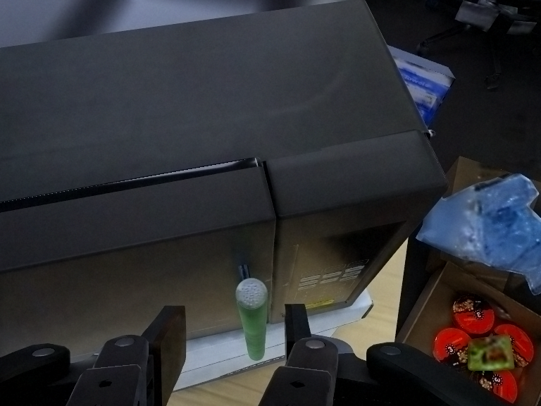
Of the two, point (338, 172) and the noodle bowl at (468, 318), which is closest to the camera? Point (338, 172)
Tell which is farther away: point (56, 283) or point (478, 375). Point (478, 375)
Depth-wise, which is further back, point (272, 271) or the green packet at (499, 352)? The green packet at (499, 352)
So how far is the green packet at (499, 352) from the noodle bowl at (468, 318), in inches? 5.3 in
Distance from camera to point (323, 101): does it exceed 17 in? Yes or no? No
